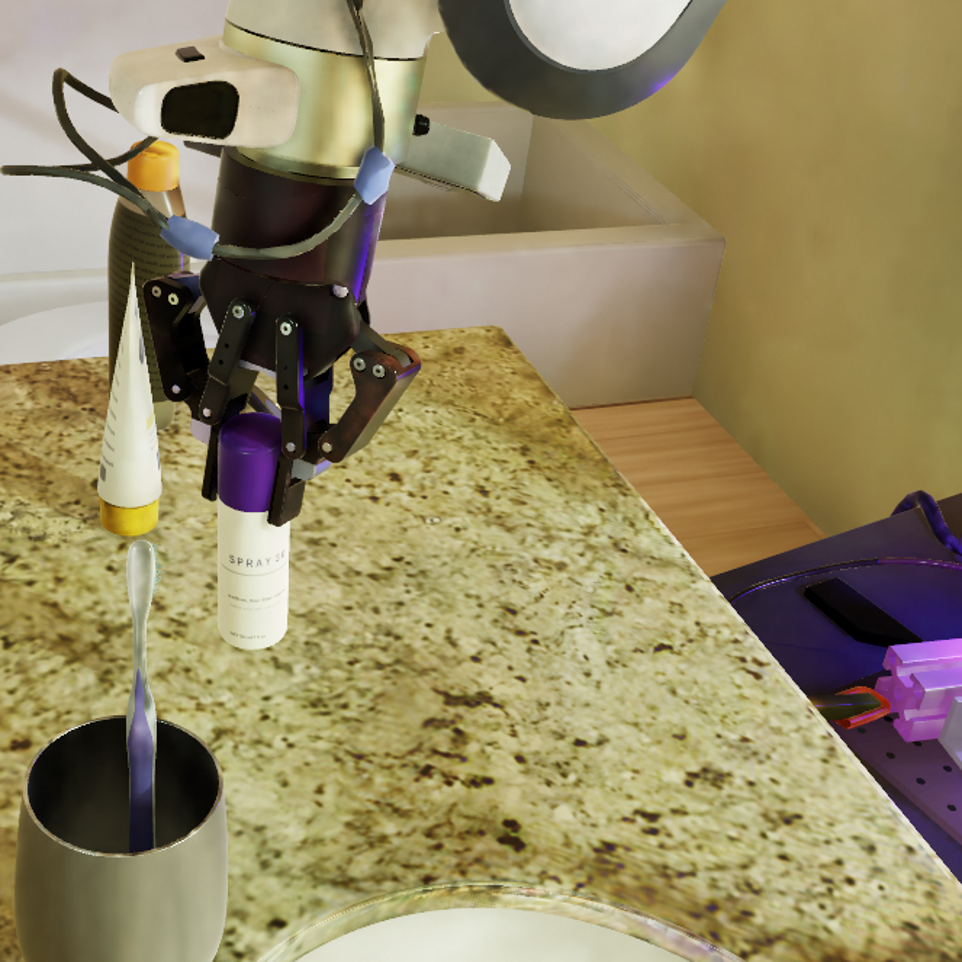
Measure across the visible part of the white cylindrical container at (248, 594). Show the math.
Physical size ≈ 3.5 cm
Edge pixels: (217, 573), (288, 573)
Size in the image = 288 − 217 = 71 px
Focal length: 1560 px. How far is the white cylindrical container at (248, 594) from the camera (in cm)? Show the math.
Distance = focal length × physical size ÷ size in the image = 1560 × 3.5 ÷ 71 = 76.9 cm
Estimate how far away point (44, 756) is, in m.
0.633
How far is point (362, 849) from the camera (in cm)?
74.9
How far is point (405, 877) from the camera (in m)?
0.737
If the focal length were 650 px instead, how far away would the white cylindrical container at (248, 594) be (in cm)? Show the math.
Distance = focal length × physical size ÷ size in the image = 650 × 3.5 ÷ 71 = 32.0 cm
